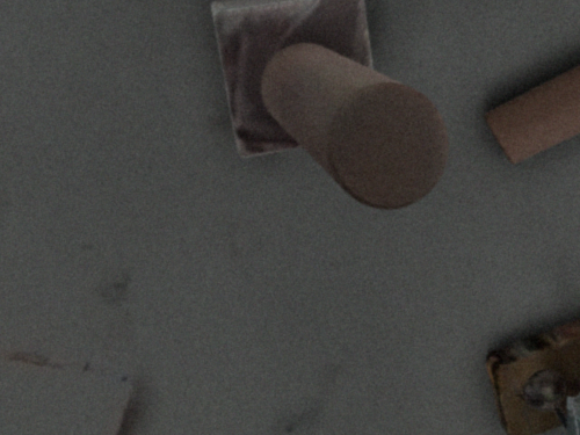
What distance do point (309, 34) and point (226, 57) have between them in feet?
0.050

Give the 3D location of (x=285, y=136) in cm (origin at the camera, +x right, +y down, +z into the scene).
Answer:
(-0.1, -1.5, 15.1)

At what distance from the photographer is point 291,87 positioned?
112mm

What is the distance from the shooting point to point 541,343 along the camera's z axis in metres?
0.200

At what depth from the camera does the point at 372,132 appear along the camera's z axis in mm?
85

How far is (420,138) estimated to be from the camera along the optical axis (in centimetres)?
8.6

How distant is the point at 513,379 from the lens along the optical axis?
0.200m

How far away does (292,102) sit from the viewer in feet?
0.354

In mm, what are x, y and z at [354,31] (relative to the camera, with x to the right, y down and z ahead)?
(12, -34, 146)

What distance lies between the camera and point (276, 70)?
0.424ft

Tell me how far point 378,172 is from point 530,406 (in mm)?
137

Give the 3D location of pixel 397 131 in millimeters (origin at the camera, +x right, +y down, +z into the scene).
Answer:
(11, -9, 85)

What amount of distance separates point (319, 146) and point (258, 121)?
0.062 m

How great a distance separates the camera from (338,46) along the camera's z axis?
0.481ft

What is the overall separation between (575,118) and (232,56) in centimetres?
7.9

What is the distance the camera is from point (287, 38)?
0.145 m
